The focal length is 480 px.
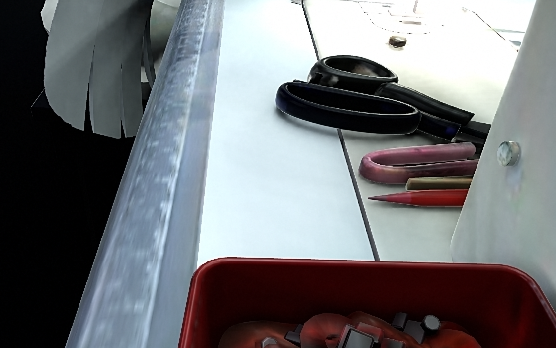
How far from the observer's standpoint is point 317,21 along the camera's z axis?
0.439 metres

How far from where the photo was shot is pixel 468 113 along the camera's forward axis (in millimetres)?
284

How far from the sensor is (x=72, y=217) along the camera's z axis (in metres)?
1.025

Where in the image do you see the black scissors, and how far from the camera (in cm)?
(337, 105), 29.8 cm

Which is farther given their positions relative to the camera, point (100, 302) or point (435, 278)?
point (100, 302)

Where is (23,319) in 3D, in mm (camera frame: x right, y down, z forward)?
(-532, 305, 1004)

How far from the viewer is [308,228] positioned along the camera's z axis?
21.6cm

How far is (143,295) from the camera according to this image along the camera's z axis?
17.8cm

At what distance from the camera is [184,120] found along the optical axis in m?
0.281

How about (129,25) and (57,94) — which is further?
(129,25)

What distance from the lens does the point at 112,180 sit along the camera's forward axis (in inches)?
55.20

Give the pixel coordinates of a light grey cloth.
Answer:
[95,41]

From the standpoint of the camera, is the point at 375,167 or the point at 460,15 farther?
the point at 460,15

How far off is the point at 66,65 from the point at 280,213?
0.335 meters

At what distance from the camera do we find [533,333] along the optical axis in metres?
0.132

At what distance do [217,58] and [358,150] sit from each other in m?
0.141

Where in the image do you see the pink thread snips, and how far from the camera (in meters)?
(370, 168), 0.242 meters

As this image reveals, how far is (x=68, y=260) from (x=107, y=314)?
1.078m

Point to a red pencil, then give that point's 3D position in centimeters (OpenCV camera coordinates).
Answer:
[432, 198], at (7.3, 1.2, 23.1)

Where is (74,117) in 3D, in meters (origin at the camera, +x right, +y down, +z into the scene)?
(-0.199, -0.055, 0.471)
